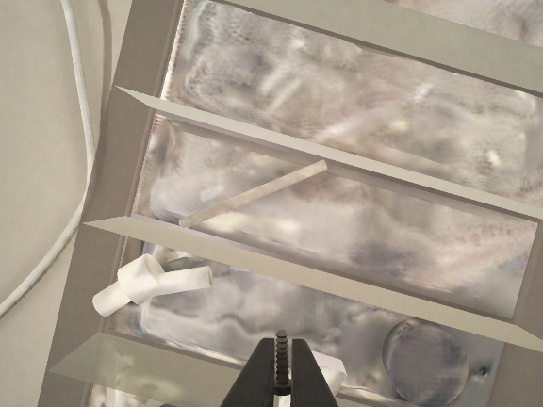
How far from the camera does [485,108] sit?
0.16 m

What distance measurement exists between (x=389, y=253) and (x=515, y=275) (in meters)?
0.06

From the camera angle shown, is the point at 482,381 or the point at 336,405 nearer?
the point at 336,405

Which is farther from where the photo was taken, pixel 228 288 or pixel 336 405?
pixel 228 288

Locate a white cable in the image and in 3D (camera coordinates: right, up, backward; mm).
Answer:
(42, 265), at (-92, -25, -180)

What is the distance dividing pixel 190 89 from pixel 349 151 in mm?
65

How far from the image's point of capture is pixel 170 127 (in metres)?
0.17

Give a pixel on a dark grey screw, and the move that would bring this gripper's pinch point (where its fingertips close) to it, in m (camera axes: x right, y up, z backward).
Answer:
[279,385], offset (-0.001, -0.006, 0.002)

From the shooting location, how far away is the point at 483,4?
15.5cm

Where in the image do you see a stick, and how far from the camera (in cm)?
[310,170], 16.1 cm

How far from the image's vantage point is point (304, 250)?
6.57 inches

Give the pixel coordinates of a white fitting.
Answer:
(133, 275)

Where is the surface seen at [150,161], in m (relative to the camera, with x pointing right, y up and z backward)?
(-0.049, 0.017, -0.178)

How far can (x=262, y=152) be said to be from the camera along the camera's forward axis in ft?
0.56

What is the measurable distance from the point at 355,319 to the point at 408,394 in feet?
0.10

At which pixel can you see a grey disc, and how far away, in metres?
(430, 350), 0.148 metres

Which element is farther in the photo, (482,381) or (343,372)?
(482,381)

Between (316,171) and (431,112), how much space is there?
4.9 cm

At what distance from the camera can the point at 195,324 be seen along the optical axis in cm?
16.4

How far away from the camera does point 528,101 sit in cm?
15.9

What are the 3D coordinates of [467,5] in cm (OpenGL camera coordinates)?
(7.1, 7.2, -15.5)

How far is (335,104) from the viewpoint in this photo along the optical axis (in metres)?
0.16
